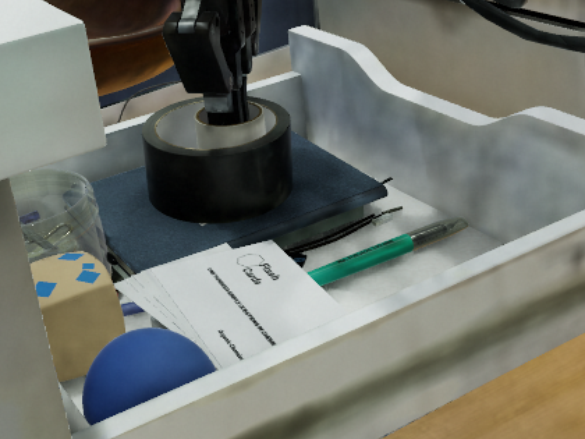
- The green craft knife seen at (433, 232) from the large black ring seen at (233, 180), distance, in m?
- 0.129 m.
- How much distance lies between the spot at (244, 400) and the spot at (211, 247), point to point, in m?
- 0.183 m.
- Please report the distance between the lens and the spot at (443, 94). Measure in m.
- 2.023 m.
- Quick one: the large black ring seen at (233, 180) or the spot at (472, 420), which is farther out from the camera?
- The spot at (472, 420).
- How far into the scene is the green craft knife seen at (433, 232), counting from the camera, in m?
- 0.626 m.
